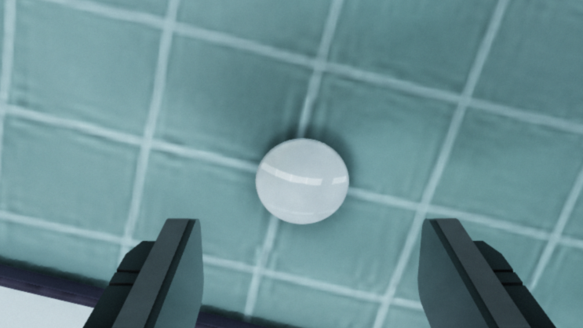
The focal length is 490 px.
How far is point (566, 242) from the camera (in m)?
0.17
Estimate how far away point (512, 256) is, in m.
0.17
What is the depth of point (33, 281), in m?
0.17
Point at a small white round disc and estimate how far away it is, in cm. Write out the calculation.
Position in the image: (300, 165)
Edges: (255, 181), (348, 181)
Span in the image = 348 − 255 = 93 px
Physical span ≈ 2.9 cm
Distance = focal length × physical span / span in the image = 490 × 2.9 / 93 = 15.3 cm
